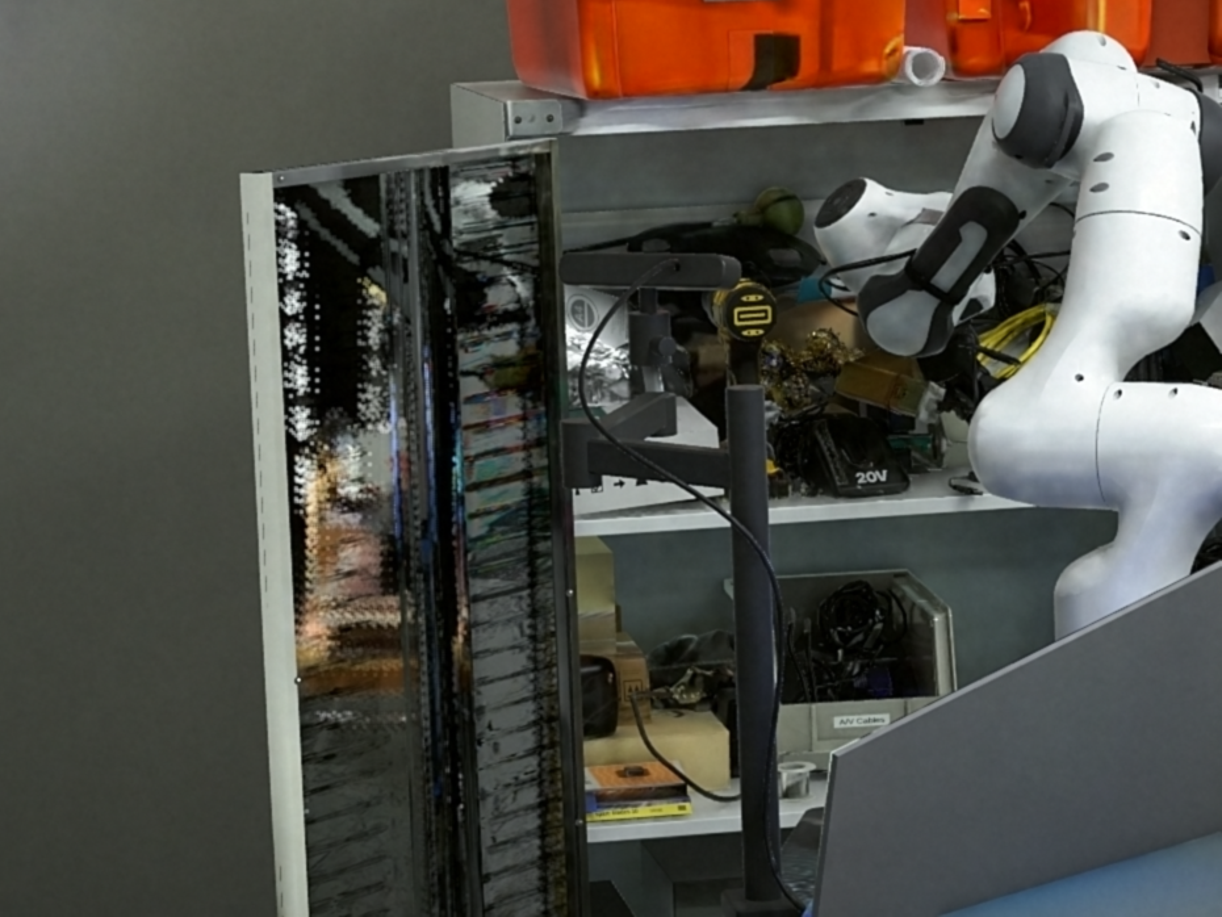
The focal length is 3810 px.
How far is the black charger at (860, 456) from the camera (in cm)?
402.9
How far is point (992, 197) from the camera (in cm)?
358.0
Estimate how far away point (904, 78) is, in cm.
374.8
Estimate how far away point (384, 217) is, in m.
3.609
